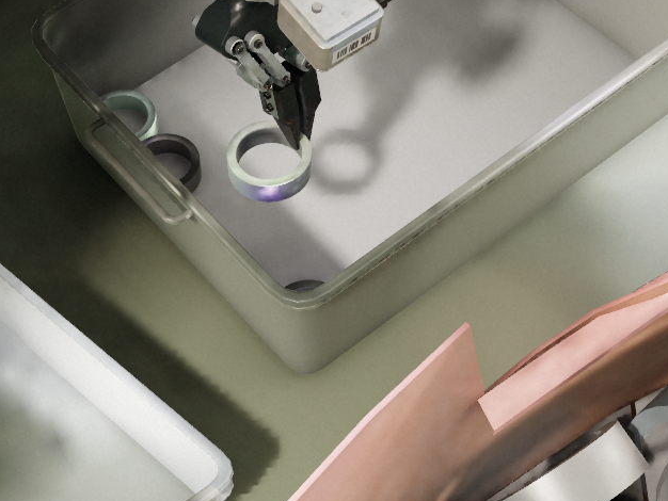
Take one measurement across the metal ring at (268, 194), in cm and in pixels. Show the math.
True span ~ 5.2 cm
Edge pixels: (227, 163), (311, 159)
Span in the image = sqrt((311 - 227)**2 + (163 - 159)**2) = 84 px
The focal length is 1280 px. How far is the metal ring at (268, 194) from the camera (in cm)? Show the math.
Distance = focal length * true span / span in the image = 1280 * 5.2 / 84 = 79.2 cm
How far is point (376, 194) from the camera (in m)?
0.912
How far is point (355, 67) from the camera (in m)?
0.980
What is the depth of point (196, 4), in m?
0.973
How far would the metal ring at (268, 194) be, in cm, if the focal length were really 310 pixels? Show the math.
Distance = focal length * true span / span in the image = 310 * 5.2 / 84 = 19.2 cm
